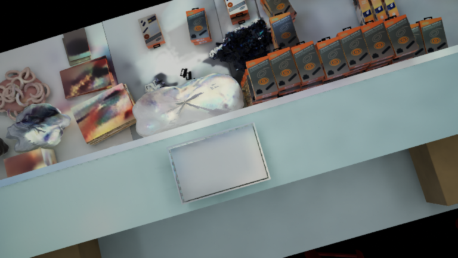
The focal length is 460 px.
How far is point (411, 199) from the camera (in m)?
2.309
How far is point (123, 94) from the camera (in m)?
2.369
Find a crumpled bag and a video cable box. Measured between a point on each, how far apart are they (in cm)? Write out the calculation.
Crumpled bag: pixel (49, 130), depth ≈ 231.7 cm
Video cable box: pixel (197, 27), depth ≈ 236.7 cm
Offset across the image ≈ 91.6 cm
Depth offset = 236.7 - 231.7 = 5.0 cm
Distance = √(offset across the image² + depth offset²) = √(91.6² + 5.0²) = 91.7 cm
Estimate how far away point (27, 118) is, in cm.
232.2
